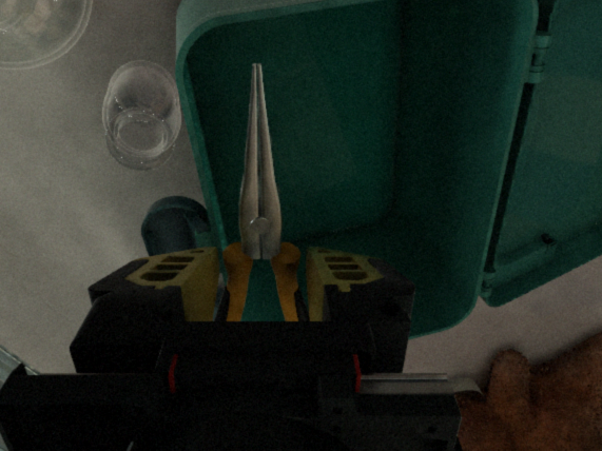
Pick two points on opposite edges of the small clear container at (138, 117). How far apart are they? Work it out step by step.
Actual size ≈ 4.2 cm
Edge pixels: (102, 115), (181, 115)
Apparent size = 181 − 102 = 79 px
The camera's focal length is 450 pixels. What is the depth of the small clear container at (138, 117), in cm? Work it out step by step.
Depth = focal length × actual size ÷ apparent size = 450 × 4.2 ÷ 79 = 23.9 cm
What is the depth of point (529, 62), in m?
0.20
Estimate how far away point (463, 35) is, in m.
0.24
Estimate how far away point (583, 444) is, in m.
0.53
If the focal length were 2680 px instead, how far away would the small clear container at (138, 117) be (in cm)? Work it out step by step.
Depth = focal length × actual size ÷ apparent size = 2680 × 4.2 ÷ 79 = 142.5 cm
